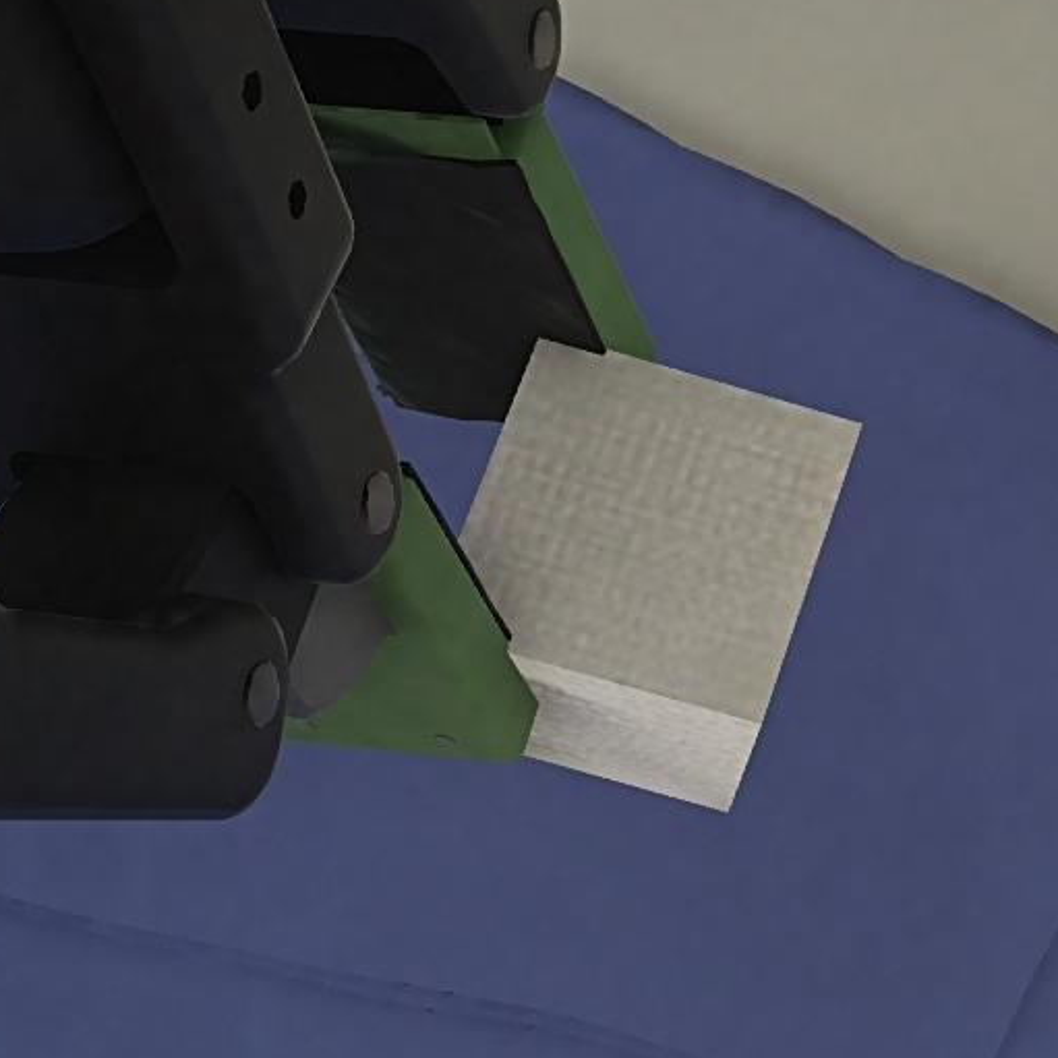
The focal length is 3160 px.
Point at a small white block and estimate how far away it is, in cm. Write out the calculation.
Position in the image: (613, 464)
Edge pixels: (565, 765), (695, 374)
Apparent size = sqrt((695 - 565)**2 + (765 - 374)**2) = 412 px
Actual size ~ 3.5 cm
Depth = focal length * actual size / apparent size = 3160 * 3.5 / 412 = 26.8 cm
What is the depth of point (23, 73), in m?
0.174
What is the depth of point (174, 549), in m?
0.206
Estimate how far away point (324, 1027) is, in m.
0.363
